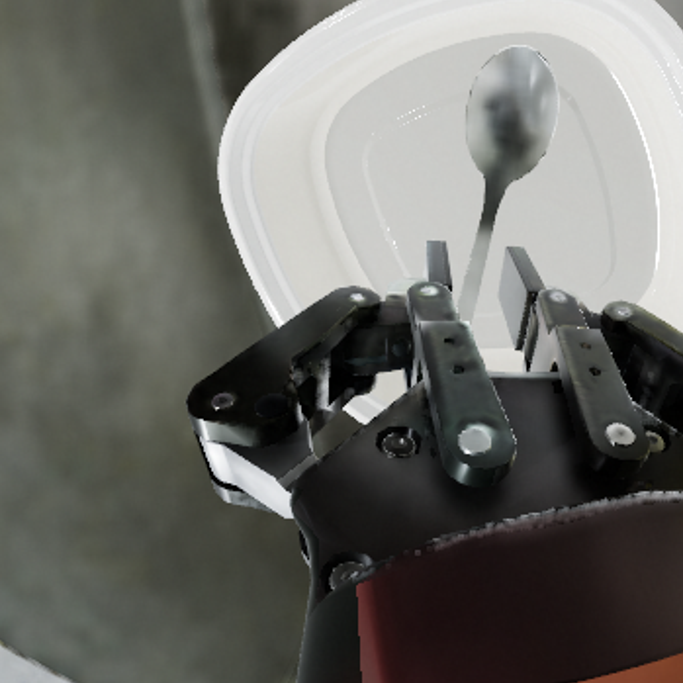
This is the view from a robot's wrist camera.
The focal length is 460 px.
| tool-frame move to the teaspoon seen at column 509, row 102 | right 1.2 cm, up 6.1 cm, forward 1.2 cm |
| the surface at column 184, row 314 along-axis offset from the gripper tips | 0.8 cm |
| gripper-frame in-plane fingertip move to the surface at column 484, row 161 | right 0.4 cm, up 3.9 cm |
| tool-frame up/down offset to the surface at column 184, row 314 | down 2.5 cm |
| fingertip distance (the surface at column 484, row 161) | 4.1 cm |
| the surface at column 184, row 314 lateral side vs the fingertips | left |
